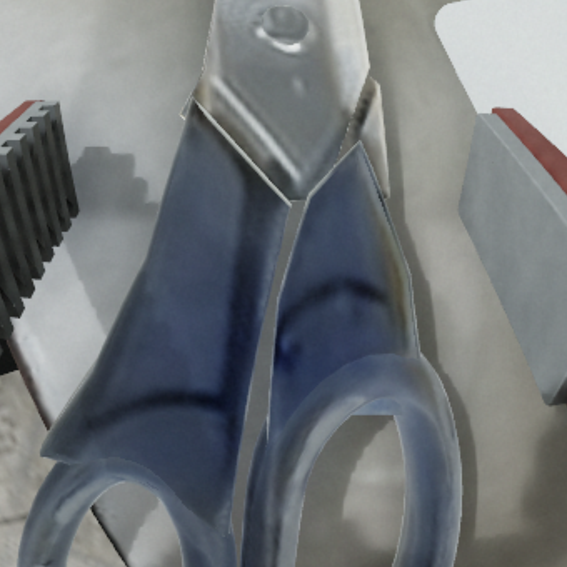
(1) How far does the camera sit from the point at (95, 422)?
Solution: about 0.075 m
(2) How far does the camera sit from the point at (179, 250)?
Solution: about 0.071 m
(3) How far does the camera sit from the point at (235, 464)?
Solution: about 0.075 m
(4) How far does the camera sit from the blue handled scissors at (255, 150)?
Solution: about 0.075 m
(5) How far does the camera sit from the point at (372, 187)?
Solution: about 0.073 m
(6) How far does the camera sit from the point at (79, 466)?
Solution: about 0.076 m
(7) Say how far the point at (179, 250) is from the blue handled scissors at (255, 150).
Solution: about 0.019 m
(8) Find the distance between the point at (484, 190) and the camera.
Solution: about 0.070 m
